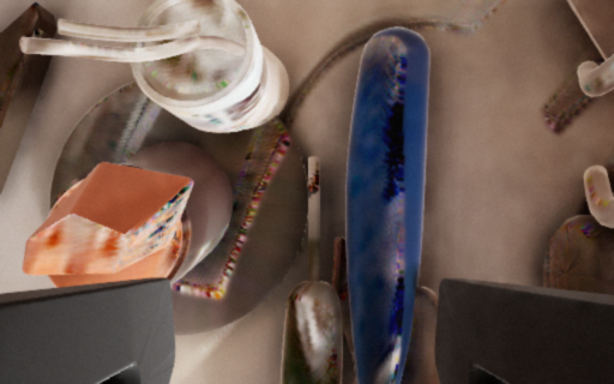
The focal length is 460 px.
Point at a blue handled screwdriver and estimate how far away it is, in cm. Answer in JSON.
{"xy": [387, 97], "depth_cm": 12.9}
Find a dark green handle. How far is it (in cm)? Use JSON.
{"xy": [306, 304], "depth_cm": 13.1}
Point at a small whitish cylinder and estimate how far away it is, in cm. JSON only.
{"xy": [241, 77], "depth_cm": 10.1}
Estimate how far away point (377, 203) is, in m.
0.123
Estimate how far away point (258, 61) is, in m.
0.106
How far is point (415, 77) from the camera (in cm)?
13.1
